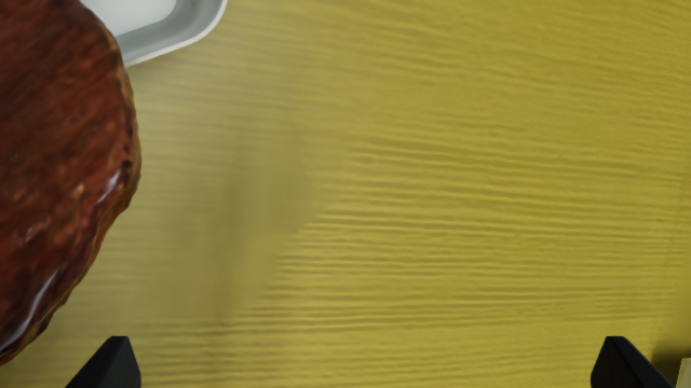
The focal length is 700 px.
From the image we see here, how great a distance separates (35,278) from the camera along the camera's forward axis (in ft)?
0.523

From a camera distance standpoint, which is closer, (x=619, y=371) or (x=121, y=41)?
(x=619, y=371)

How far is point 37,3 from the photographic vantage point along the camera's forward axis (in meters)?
0.190

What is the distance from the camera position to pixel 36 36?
18.6 centimetres

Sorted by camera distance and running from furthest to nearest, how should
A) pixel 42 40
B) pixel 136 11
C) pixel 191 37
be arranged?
pixel 136 11 > pixel 191 37 > pixel 42 40

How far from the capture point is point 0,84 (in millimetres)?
179

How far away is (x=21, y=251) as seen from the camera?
0.162 meters

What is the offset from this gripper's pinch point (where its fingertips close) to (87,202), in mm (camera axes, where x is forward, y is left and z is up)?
(38, 65, 28)

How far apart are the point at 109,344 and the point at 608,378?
88mm

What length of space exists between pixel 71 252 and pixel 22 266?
1.1 cm

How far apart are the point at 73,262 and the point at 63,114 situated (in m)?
0.038

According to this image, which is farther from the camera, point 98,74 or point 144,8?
point 144,8

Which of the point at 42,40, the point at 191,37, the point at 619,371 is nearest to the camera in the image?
the point at 619,371

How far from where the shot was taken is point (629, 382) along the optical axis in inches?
4.54

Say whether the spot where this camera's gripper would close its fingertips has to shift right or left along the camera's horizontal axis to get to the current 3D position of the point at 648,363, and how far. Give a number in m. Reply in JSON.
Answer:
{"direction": "right", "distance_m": 0.046}

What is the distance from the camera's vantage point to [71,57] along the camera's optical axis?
18.1cm

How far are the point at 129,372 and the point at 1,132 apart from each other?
0.266ft

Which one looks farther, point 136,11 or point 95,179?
point 136,11

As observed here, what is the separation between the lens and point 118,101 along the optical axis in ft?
0.581

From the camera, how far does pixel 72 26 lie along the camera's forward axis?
18.6 cm

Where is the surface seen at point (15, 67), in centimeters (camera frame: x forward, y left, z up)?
(18.1, 8.5, 3.3)

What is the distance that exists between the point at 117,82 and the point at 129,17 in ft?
0.199

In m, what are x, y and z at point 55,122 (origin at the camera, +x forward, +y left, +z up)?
(0.175, 0.072, 0.018)

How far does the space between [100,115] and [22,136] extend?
0.020 metres

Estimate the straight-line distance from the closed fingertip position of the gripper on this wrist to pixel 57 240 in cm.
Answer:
8.1

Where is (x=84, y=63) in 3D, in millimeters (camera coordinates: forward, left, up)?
(181, 67, 34)
